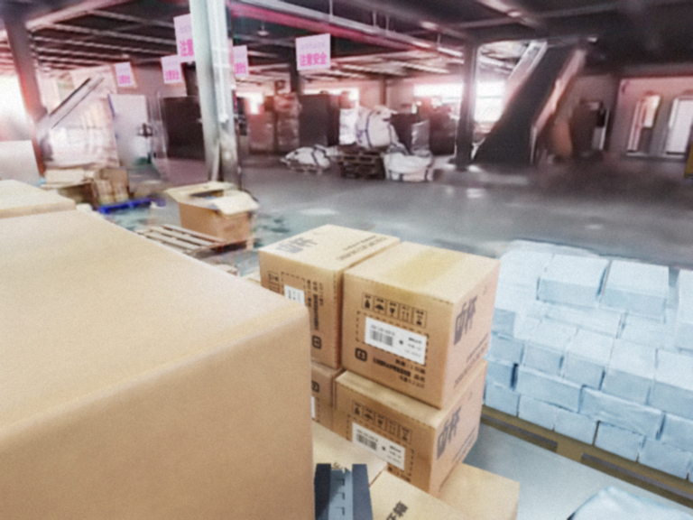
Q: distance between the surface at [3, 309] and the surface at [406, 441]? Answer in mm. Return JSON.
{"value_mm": 430}
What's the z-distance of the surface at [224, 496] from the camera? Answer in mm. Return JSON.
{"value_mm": 69}
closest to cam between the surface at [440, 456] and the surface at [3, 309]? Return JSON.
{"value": "surface at [3, 309]"}
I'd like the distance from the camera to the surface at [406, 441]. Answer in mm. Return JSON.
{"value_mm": 444}
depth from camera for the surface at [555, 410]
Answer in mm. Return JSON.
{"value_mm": 1783}
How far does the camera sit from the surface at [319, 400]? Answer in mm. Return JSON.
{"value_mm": 522}
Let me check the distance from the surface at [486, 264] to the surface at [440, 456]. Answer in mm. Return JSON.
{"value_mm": 217}
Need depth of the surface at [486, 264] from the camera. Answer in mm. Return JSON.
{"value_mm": 499}
